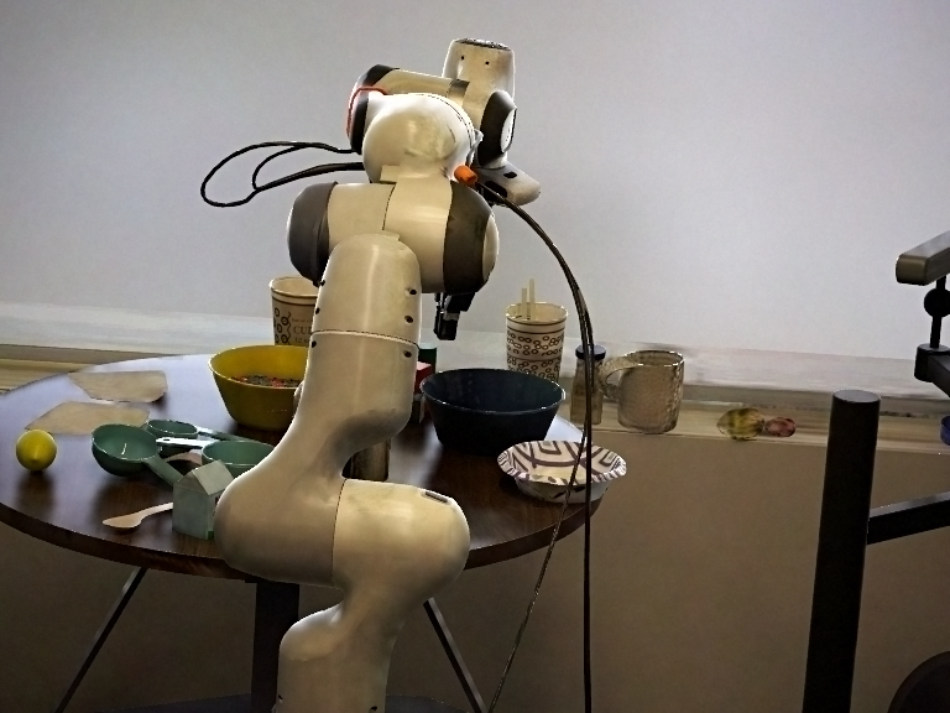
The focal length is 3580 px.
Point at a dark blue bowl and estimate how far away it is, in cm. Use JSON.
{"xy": [497, 410], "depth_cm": 438.3}
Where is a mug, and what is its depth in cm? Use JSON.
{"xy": [658, 411], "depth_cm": 497.5}
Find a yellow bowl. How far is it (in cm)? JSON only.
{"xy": [250, 395], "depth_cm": 427.7}
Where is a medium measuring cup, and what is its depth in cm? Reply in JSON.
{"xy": [125, 445], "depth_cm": 416.2}
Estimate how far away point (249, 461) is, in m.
4.102
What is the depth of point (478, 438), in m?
4.250
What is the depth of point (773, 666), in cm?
509.0
